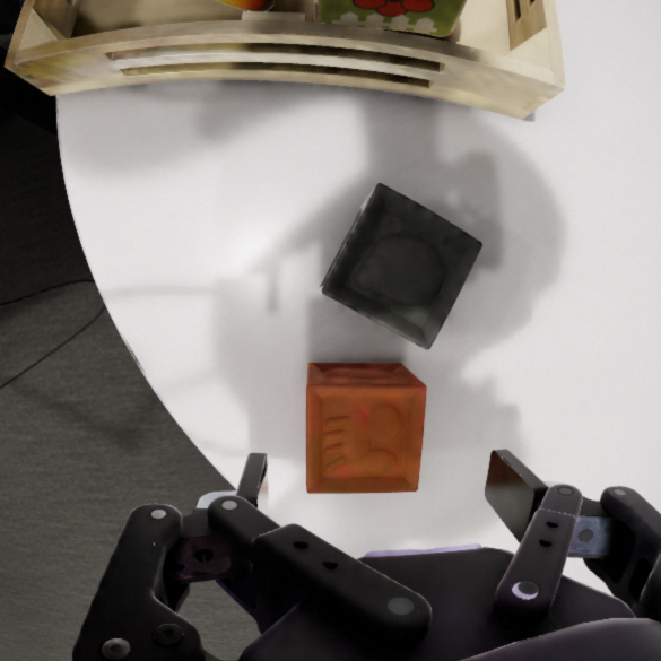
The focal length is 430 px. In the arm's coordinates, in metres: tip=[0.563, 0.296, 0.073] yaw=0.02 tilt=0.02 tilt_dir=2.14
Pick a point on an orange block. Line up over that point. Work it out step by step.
Orange block: at (348, 432)
Spot straight below the gripper: (369, 438)
Offset right in the picture ≈ -0.010 m
Offset up in the picture ≈ 0.003 m
Picture right, in the arm's axes = (cos(yaw), sin(yaw)) = (cos(0.02), sin(0.02)) = (1.000, 0.020)
Picture up, in the arm's axes = (-sin(yaw), cos(yaw)) = (-0.020, 1.000)
Move = offset right × picture right + offset up × picture up = -0.010 × (1.000, 0.020) + 0.003 × (-0.020, 1.000) = (-0.010, 0.003) m
Target = tip + move = (0.563, 0.296) + (-0.010, 0.003) = (0.553, 0.299) m
Length of the move = √((-0.010)² + 0.003²) = 0.010 m
Lined up to begin with (within 0.02 m)? 0.010 < 0.02, so yes
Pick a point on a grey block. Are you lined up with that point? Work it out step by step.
Grey block: at (377, 278)
Spot straight below the gripper: (369, 438)
Offset right in the picture ≈ 0.000 m
Offset up in the picture ≈ 0.072 m
Picture right, in the arm's axes = (cos(yaw), sin(yaw)) = (cos(0.02), sin(0.02)) = (1.000, 0.020)
Picture up, in the arm's axes = (-sin(yaw), cos(yaw)) = (-0.020, 1.000)
Move = offset right × picture right + offset up × picture up = 0.000 × (1.000, 0.020) + 0.072 × (-0.020, 1.000) = (-0.001, 0.072) m
Target = tip + move = (0.563, 0.296) + (-0.001, 0.072) = (0.562, 0.368) m
Length of the move = √((-0.001)² + 0.072²) = 0.072 m
Lined up (within 0.02 m)? 0.072 ≥ 0.02, so no
